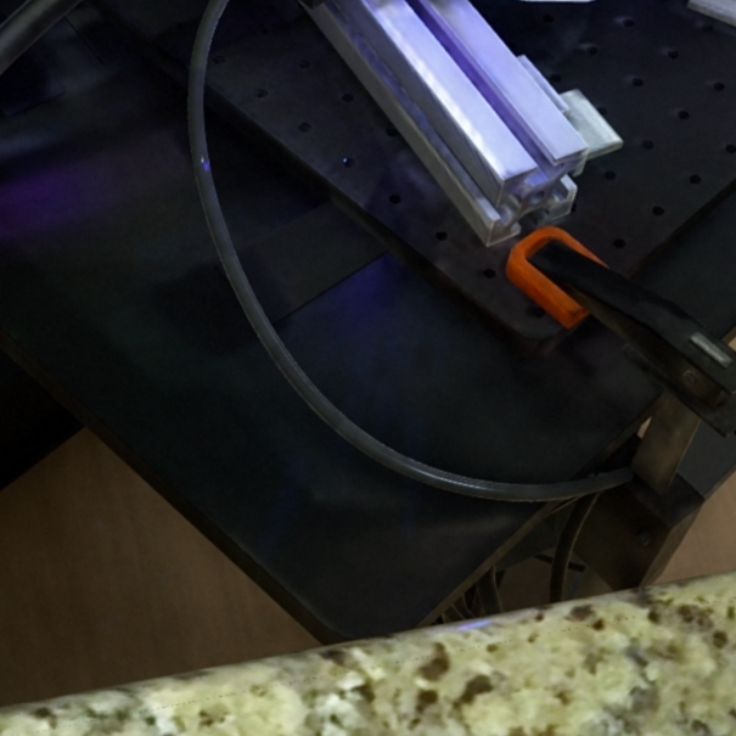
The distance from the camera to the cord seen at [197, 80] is 648mm.
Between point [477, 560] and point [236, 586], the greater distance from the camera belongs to point [236, 586].
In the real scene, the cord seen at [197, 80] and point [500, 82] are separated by 119mm, point to point.
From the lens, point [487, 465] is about 643mm away.
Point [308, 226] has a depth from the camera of 696mm.
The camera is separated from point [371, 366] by 663mm.
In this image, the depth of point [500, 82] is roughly 677mm.
